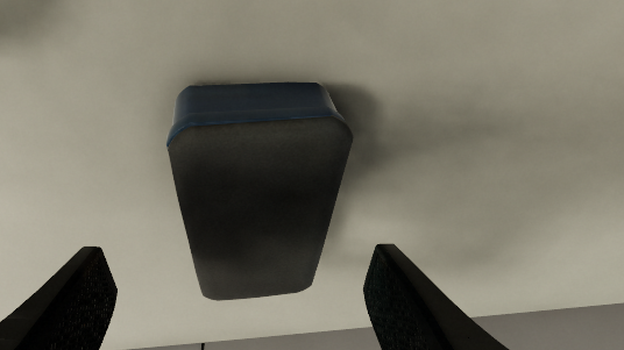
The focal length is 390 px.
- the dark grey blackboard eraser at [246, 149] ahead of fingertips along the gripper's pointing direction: 0.6 cm
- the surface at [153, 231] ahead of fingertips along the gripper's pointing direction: 5.9 cm
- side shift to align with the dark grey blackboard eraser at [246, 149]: 0.2 cm to the right
